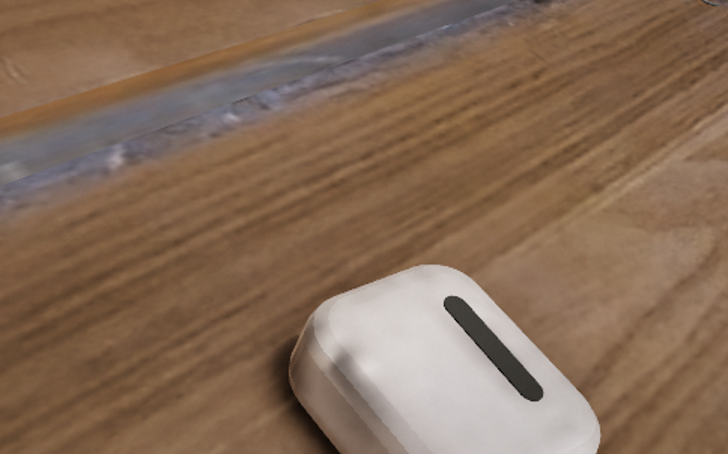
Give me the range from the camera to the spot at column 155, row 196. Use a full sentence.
From the viewpoint of this photo, the spot at column 155, row 196 is 241 millimeters away.

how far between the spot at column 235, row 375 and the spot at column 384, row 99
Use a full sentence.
The Euclidean distance from the spot at column 235, row 375 to the spot at column 384, row 99 measures 112 millimeters.

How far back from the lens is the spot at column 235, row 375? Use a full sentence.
The depth of the spot at column 235, row 375 is 212 millimeters.

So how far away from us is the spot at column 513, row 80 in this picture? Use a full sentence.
Seen from the camera, the spot at column 513, row 80 lies at a depth of 332 millimeters.

